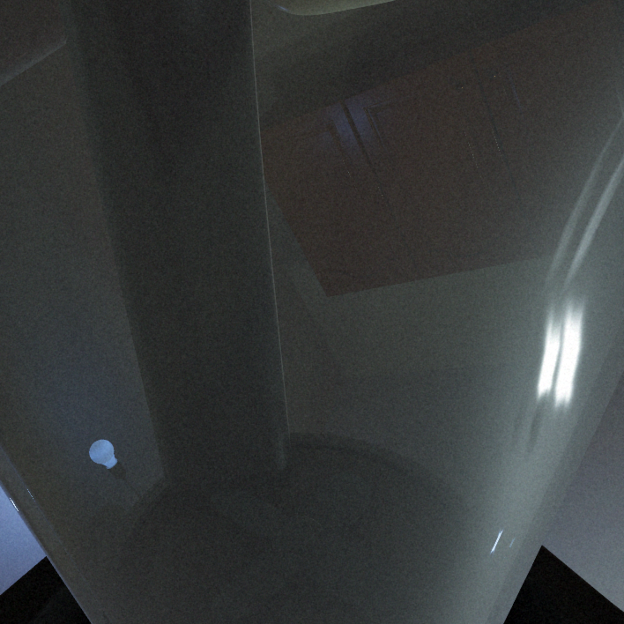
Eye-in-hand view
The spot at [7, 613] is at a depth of 7 centimeters.
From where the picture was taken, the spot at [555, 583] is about 8 centimeters away.
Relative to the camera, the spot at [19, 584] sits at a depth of 8 centimeters.
